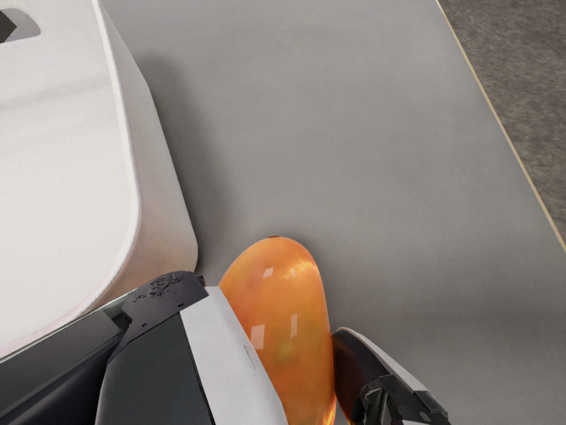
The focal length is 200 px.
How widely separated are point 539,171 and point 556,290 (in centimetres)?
160.3

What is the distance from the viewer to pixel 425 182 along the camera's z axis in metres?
0.189

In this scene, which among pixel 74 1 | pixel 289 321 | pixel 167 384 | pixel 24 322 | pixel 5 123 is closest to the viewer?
pixel 167 384

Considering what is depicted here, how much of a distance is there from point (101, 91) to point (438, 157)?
1.212ft

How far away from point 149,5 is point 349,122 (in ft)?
1.126

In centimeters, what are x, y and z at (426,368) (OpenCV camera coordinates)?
(9.8, 10.7, 13.5)

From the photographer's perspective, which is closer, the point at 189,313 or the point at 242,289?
the point at 189,313

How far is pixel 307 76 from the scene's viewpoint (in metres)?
0.240

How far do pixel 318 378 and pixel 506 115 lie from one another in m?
1.979

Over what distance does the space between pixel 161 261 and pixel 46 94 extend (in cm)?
27.1

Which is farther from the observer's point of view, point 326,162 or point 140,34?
point 140,34

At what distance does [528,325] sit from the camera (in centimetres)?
14.6

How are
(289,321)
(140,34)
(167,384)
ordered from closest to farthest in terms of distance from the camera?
(167,384) < (289,321) < (140,34)

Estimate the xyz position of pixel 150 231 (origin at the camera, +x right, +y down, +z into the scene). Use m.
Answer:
(-0.059, 0.008, 0.089)

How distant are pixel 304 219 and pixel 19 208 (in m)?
0.243

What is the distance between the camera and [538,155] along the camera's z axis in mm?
1164

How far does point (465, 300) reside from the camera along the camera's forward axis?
15.1cm

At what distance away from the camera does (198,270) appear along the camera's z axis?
0.511 feet

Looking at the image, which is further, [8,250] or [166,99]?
[166,99]

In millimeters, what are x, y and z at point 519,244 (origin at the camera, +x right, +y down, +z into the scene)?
(201, 27, 168)

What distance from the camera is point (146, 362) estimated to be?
27mm

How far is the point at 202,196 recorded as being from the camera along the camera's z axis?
0.587ft

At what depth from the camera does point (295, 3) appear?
0.299 meters
